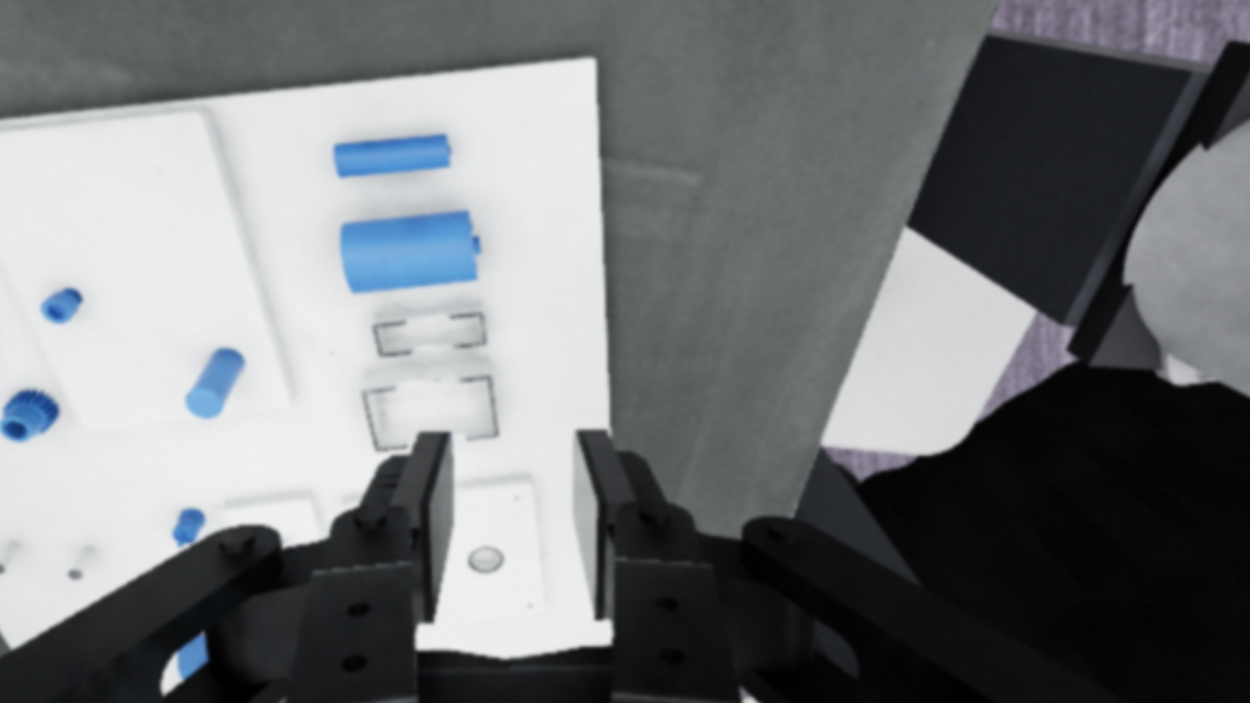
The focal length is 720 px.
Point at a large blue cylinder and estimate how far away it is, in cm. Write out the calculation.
Position in the image: (406, 259)
Opposite edges: (340, 259), (479, 244)
Apparent size = sqrt((479 - 340)**2 + (259 - 244)**2) = 140 px
Real size ~ 6.2 cm
Depth = focal length * real size / apparent size = 720 * 6.2 / 140 = 31.9 cm
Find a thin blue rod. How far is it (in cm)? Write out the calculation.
Position in the image: (415, 150)
Opposite edges: (334, 161), (450, 150)
Apparent size = sqrt((450 - 334)**2 + (161 - 150)**2) = 117 px
Real size ~ 5.1 cm
Depth = focal length * real size / apparent size = 720 * 5.1 / 117 = 31.4 cm
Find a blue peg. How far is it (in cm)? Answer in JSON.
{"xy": [205, 400], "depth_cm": 32.1}
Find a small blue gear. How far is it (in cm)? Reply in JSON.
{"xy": [33, 404], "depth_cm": 36.0}
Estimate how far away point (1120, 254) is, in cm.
39.1
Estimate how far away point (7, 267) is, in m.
0.322
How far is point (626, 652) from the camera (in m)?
0.073
